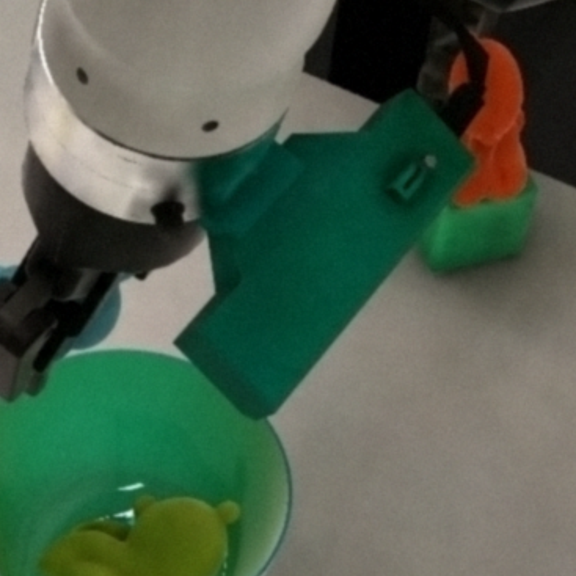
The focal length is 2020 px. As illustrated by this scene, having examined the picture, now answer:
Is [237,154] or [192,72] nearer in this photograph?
[192,72]

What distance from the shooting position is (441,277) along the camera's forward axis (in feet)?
3.62

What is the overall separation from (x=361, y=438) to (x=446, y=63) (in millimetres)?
246

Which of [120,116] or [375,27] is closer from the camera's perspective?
[120,116]

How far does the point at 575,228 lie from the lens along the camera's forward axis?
3.717 ft

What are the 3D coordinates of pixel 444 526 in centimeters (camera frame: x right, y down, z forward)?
(7.8, 11.8, 100.3)

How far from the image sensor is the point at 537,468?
1030 millimetres

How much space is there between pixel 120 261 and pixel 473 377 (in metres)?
0.38

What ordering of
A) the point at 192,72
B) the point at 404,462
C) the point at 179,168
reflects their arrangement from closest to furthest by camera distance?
1. the point at 192,72
2. the point at 179,168
3. the point at 404,462

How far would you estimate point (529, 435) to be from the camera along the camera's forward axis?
1.04 metres

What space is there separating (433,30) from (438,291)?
0.516 ft

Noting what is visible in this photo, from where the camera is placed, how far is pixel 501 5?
66.1cm

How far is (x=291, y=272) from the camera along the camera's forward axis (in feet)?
2.26

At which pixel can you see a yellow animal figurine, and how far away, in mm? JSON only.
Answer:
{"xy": [173, 546], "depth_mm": 932}

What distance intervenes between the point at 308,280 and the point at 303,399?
0.36 m

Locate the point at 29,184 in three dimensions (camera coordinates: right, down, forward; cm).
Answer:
(-9.3, -3.7, 72.5)

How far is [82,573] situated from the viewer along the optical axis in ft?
3.04

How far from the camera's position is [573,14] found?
6.681 ft
